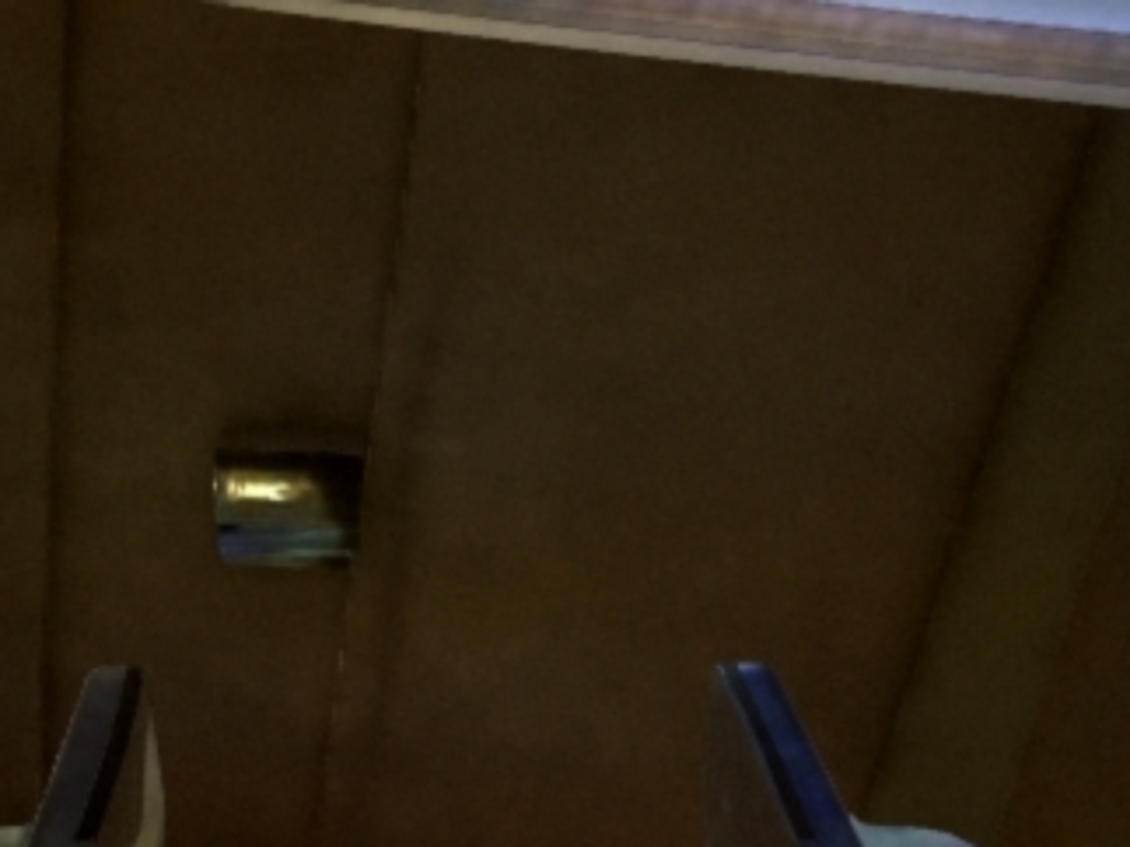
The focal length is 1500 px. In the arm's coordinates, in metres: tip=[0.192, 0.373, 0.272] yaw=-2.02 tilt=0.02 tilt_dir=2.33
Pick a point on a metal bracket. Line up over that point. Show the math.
Metal bracket: pixel (267, 484)
Going straight down, the gripper lands at: (409, 186)
Offset right in the image ~ -0.040 m
Offset up in the image ~ -0.083 m
Image right, in the arm's axes = (cos(yaw), sin(yaw)) = (cos(-2.02), sin(-2.02)) = (-0.434, -0.901)
Image up, in the arm's axes = (-sin(yaw), cos(yaw)) = (0.901, -0.434)
Move = offset right * image right + offset up * image up = -0.040 * (-0.434, -0.901) + (-0.083) * (0.901, -0.434) = (-0.057, 0.072) m
New position = tip + move = (0.192, 0.373) + (-0.057, 0.072) = (0.135, 0.445) m
Length of the move = sqrt((-0.057)**2 + 0.072**2) = 0.092 m
Already lined up (within 0.02 m)? 0.092 >= 0.02, so no
